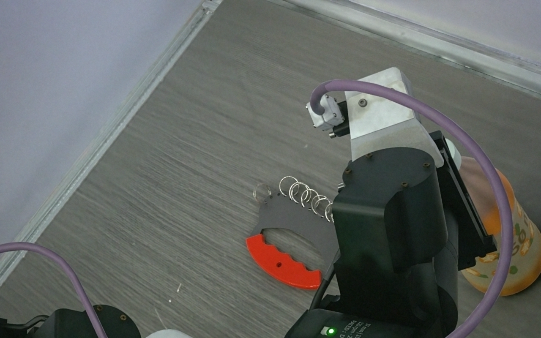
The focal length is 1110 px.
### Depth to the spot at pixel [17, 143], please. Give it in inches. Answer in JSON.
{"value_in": 56.4}

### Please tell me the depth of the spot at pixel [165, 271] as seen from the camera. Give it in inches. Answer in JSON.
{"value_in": 49.4}

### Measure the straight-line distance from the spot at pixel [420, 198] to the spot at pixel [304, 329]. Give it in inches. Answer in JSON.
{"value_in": 4.1}

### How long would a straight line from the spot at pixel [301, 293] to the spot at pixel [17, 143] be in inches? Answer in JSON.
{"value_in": 19.1}

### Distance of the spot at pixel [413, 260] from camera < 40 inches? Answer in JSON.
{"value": true}

